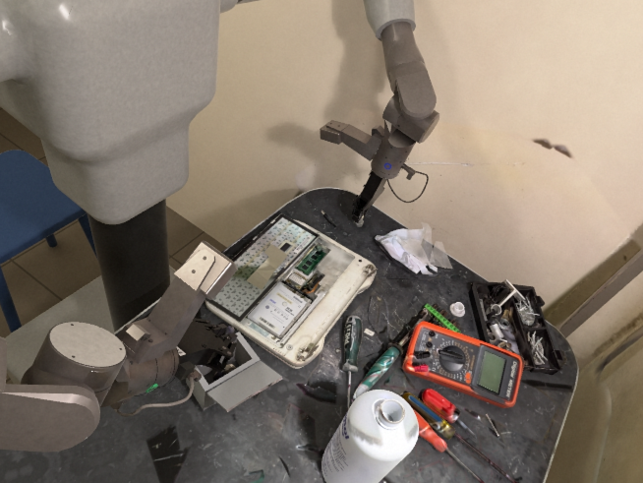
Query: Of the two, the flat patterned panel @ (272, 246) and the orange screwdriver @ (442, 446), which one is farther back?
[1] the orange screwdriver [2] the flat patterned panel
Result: 2
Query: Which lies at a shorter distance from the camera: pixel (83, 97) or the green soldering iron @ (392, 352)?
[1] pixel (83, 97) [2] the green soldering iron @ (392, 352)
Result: 1
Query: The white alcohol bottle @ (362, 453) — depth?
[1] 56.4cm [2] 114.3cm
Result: 1
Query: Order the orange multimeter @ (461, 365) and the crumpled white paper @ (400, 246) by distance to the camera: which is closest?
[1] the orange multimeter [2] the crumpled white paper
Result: 1
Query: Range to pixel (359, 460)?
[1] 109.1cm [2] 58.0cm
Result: 2
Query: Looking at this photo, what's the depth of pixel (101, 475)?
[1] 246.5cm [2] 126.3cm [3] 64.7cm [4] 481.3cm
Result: 3
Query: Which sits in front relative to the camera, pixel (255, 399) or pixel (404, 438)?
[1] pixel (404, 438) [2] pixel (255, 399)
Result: 1
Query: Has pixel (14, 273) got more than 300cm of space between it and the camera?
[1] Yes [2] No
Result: 2
